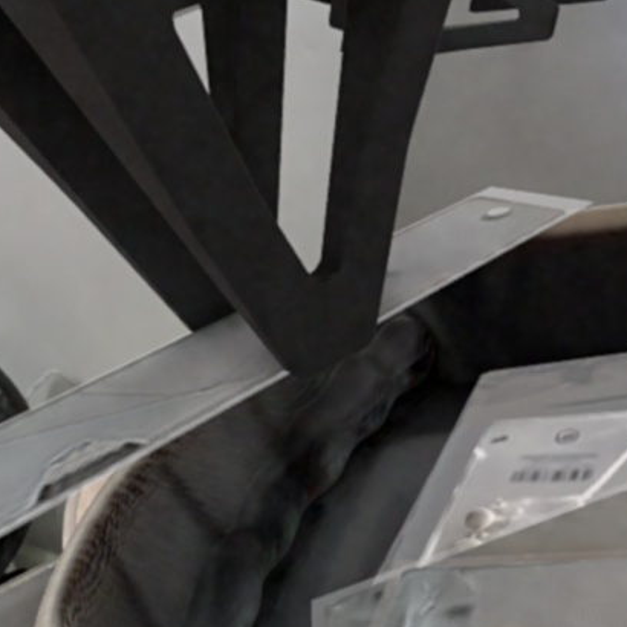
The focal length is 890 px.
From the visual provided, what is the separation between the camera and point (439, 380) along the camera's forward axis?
32.2 cm

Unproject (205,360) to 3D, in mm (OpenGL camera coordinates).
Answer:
(-16, -7, -150)

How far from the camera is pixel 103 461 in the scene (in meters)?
0.128

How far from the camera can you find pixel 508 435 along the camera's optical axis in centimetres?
27.8

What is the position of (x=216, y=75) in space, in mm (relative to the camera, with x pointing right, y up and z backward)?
(-18, 44, -165)

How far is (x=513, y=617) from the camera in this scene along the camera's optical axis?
0.660ft

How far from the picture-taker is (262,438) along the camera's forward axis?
10.17 inches

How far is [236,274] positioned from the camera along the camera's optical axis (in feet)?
0.405

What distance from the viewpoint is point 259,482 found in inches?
9.85

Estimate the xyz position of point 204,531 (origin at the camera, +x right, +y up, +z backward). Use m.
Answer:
(-0.024, -0.049, -0.228)

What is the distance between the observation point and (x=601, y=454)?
25.1 centimetres

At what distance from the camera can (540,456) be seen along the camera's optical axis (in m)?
0.261
